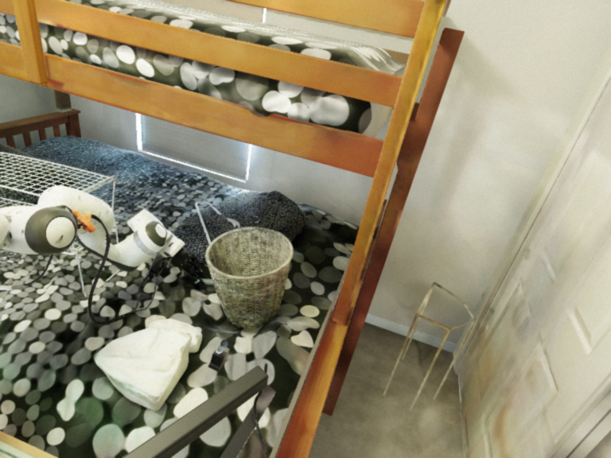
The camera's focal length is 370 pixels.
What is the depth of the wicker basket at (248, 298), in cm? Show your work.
Actual size ≈ 34.1 cm
Opposite edges: (232, 323), (255, 226)
Size in pixels = √((255 − 232)² + (323 − 226)²) = 100 px
Depth = focal length × actual size / size in pixels = 370 × 34.1 / 100 = 126.2 cm
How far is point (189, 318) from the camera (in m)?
1.275
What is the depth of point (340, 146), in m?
0.941
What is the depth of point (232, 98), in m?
0.981
